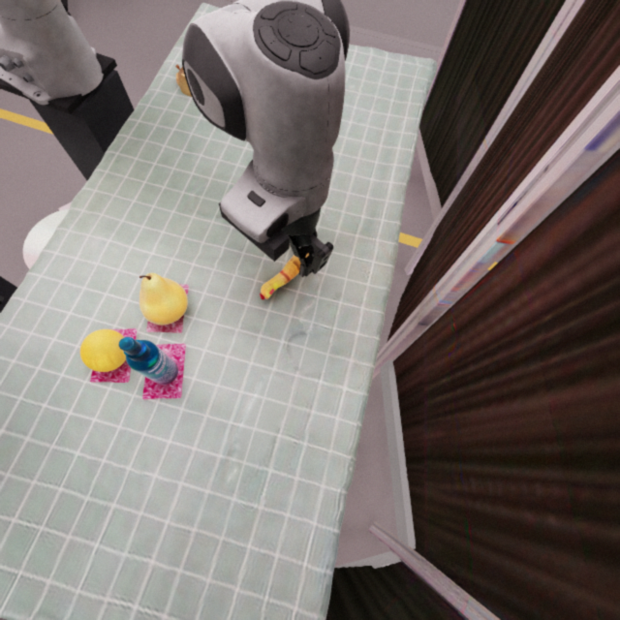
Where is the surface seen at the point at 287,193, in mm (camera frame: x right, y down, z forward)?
(-24, -123, 385)

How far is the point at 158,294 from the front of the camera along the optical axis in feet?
1.789

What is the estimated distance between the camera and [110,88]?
82.1cm

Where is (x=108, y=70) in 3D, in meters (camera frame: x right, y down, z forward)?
(-0.446, -0.530, 0.808)

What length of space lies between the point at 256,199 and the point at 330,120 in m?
0.115

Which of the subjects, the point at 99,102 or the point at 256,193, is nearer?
the point at 256,193

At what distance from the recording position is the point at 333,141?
34.8 cm

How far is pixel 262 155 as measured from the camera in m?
0.362

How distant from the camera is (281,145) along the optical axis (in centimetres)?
32.9

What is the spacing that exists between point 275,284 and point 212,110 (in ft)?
0.990

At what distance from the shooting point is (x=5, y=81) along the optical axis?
76.7 cm

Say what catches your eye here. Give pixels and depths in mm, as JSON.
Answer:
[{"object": "yellow rubber chicken toy", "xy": [287, 272], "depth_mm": 618}, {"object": "yellow ball", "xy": [98, 348], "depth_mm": 512}, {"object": "yellow pear", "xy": [157, 291], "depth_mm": 543}, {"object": "blue spray bottle", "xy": [164, 369], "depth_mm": 508}]

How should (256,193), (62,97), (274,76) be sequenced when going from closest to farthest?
(274,76)
(256,193)
(62,97)

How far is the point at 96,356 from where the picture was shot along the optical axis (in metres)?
0.512

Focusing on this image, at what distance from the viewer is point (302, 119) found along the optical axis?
0.304 metres

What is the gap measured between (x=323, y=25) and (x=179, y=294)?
408mm

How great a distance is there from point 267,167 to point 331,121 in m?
0.080

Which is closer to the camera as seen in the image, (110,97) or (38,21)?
(38,21)
